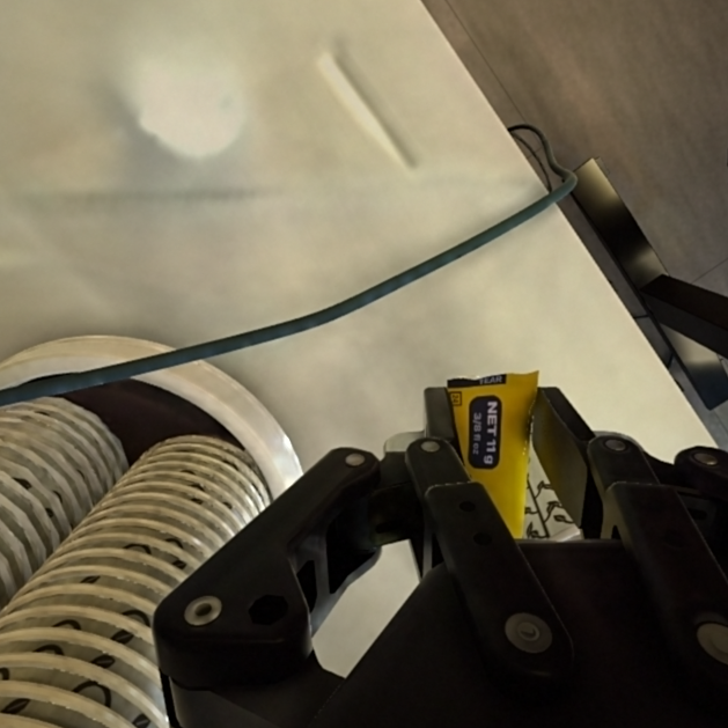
is pixel (x=703, y=516) more distant from the lens than pixel (x=589, y=198)
Reply YES or NO.
NO

What is the Euclidean distance between pixel (x=270, y=38) and pixel (x=589, y=198)? [cm] Spell it out.
eighty-seven centimetres

How much distance separates the camera from pixel (x=404, y=167)? [cm] Spell it out.
twenty-seven centimetres

I'd like the distance from the camera to pixel (x=678, y=241). [cm] Spell it out.
one hundred nine centimetres

How far are pixel (x=703, y=516) and pixel (x=159, y=320) from each other? [cm] Spell it out.
twenty-nine centimetres

If I'm looking through this camera, how far away is pixel (x=149, y=147)? [cm] Spell it out.
twenty-eight centimetres

In terms of depth, which comes first from the camera: pixel (x=270, y=38) or pixel (x=159, y=320)?
pixel (x=270, y=38)

